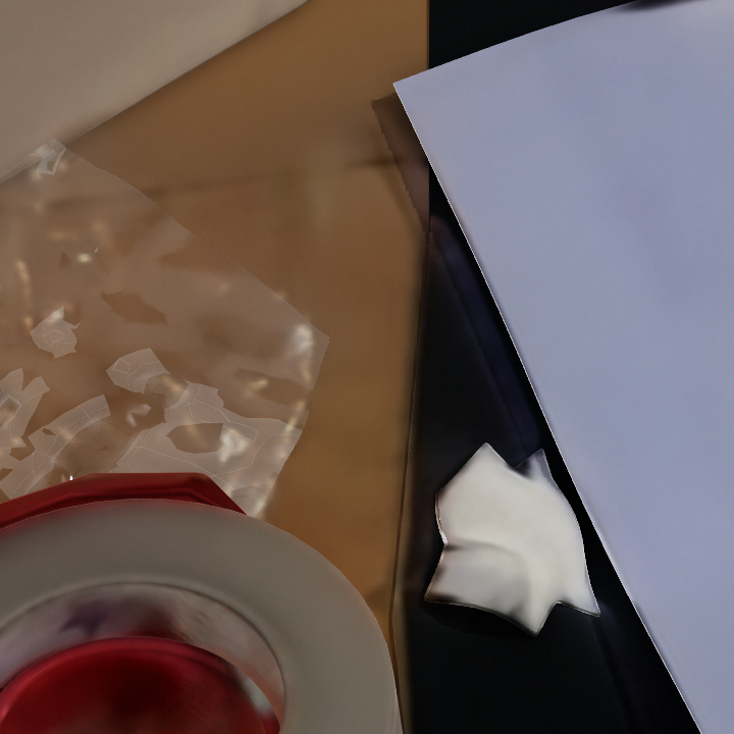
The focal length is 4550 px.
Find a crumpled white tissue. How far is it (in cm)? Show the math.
Location: (517, 521)
Opposite edges: (439, 531), (583, 547)
Apparent span = sqrt((583 - 439)^2 + (547 - 531)^2) = 145 px
Real span ≈ 3.7 cm
Depth = focal length * real span / apparent span = 4550 * 3.7 / 145 = 116.1 cm
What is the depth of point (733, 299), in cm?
118.0
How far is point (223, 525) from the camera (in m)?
1.077
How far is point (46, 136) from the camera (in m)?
1.214
